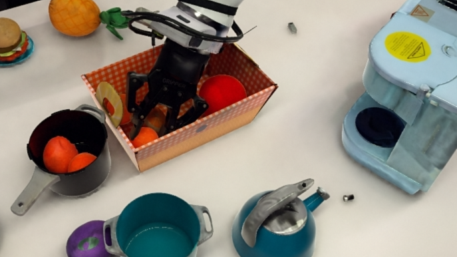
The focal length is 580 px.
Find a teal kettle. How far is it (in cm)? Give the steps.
Position in the image: (253, 251)
Edges: (238, 211), (315, 234)
Size in pixels = √((315 - 238)² + (234 - 211)²) = 80 px
Actual size ≈ 11.4 cm
Depth = focal length · actual size / size in pixels = 580 · 11.4 / 80 = 82.7 cm
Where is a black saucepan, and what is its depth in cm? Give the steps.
Position in the image: (68, 184)
Edges: (43, 119), (69, 196)
Size in pixels = √((69 - 43)² + (196 - 119)²) = 81 px
Actual size ≈ 12.2 cm
Depth = focal length · actual size / size in pixels = 580 · 12.2 / 81 = 87.4 cm
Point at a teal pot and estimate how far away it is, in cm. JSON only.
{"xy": [146, 227], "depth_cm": 86.1}
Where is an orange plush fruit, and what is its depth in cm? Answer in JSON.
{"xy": [74, 19], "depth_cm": 106.5}
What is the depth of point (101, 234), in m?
0.78
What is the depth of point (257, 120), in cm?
101.4
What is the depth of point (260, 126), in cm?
100.5
